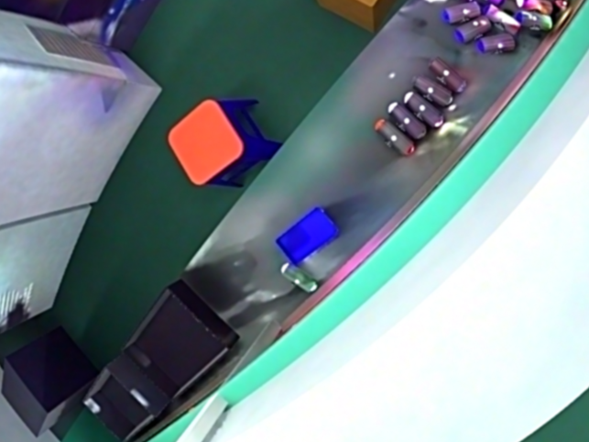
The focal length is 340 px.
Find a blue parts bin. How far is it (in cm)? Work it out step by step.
Position in the image: (310, 233)
Edges: (284, 254), (328, 218)
Span in pixels = √((328 − 284)² + (254 − 218)²) = 57 px
True span ≈ 16.6 cm
Depth = focal length × true span / span in pixels = 340 × 16.6 / 57 = 99.0 cm
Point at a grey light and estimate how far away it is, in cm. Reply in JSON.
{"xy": [533, 24], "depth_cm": 60.4}
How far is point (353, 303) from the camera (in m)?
0.531
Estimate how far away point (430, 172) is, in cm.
83.0
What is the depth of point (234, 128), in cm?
129.6
